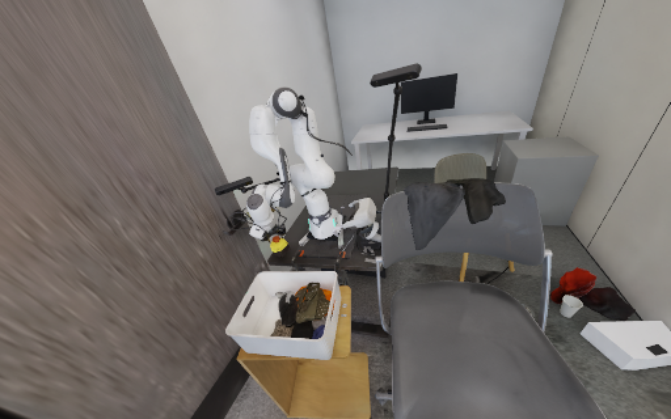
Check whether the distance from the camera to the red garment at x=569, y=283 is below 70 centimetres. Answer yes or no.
No.

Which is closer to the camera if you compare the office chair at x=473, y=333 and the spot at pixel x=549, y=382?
The spot at pixel x=549, y=382.

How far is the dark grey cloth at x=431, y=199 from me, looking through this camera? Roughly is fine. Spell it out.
Seventy-seven centimetres.

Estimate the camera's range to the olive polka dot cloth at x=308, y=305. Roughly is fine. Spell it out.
Ninety centimetres.

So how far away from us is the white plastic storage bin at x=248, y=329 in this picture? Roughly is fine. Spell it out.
Ninety-five centimetres.

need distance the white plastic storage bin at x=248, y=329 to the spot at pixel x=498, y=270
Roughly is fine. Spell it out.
One hundred eighty-five centimetres.

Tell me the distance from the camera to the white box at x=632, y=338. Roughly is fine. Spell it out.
One hundred nineteen centimetres.

